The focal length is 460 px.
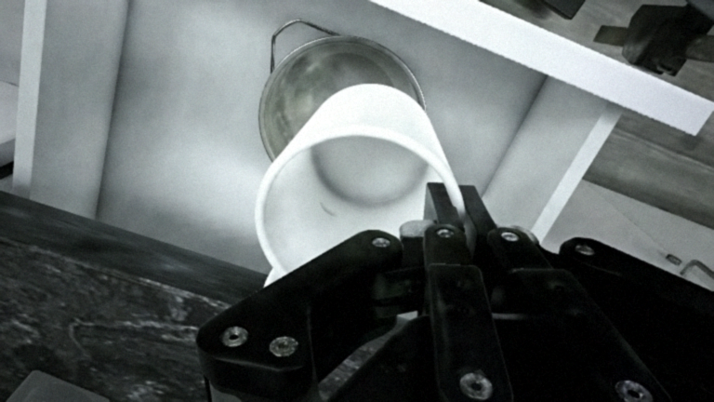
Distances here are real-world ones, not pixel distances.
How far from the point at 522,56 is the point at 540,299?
6.83 inches

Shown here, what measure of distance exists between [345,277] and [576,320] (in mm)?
49

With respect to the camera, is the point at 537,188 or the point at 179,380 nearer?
the point at 179,380

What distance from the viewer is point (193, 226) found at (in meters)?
0.427

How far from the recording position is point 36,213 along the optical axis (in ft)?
0.836

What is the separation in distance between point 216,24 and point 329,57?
91 millimetres

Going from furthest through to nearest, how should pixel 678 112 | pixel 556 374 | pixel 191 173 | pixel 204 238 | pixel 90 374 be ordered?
pixel 204 238 > pixel 191 173 > pixel 90 374 > pixel 678 112 > pixel 556 374

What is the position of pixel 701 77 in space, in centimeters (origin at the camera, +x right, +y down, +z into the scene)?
(78.0, -27.9, 103.2)

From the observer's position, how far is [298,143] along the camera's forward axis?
0.143 m

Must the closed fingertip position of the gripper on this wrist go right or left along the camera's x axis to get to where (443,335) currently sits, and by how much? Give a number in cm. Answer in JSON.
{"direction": "left", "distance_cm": 1.9}

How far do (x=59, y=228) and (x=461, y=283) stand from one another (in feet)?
0.789

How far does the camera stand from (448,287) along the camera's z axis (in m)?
0.097

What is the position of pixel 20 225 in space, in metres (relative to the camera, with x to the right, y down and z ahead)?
(-0.179, 0.013, 0.242)

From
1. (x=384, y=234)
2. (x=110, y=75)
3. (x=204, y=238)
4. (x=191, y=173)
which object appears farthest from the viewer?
(x=204, y=238)

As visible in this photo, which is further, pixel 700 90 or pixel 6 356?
pixel 700 90

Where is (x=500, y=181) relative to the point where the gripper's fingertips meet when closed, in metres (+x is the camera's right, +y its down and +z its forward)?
(0.087, -0.018, 0.213)

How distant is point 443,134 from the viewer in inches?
15.25

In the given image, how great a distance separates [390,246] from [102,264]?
18.6 centimetres

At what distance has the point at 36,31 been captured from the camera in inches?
10.35

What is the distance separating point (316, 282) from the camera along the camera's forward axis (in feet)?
0.342

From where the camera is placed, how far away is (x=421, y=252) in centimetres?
12.8

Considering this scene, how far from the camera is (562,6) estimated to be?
2.906 ft

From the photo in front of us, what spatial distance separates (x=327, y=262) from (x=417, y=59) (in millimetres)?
287

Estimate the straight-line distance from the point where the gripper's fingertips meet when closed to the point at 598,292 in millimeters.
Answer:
60

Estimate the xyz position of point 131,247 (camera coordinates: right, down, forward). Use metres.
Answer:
(-0.128, 0.026, 0.259)

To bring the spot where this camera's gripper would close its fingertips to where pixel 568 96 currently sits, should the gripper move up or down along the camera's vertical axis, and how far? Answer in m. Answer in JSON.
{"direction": "up", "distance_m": 0.077}

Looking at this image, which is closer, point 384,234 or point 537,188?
point 384,234
